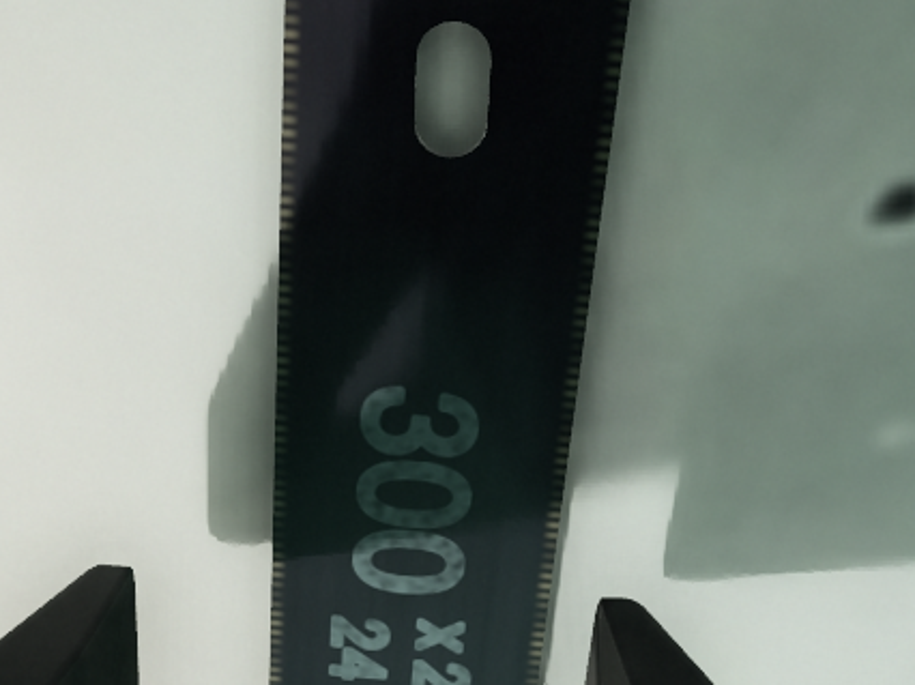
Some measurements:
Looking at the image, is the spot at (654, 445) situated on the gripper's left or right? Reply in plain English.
Right, judging by the image.
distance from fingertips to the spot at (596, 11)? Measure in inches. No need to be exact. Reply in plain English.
Roughly 2 inches.
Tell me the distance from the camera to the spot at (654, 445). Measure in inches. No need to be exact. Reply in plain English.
Approximately 5 inches.
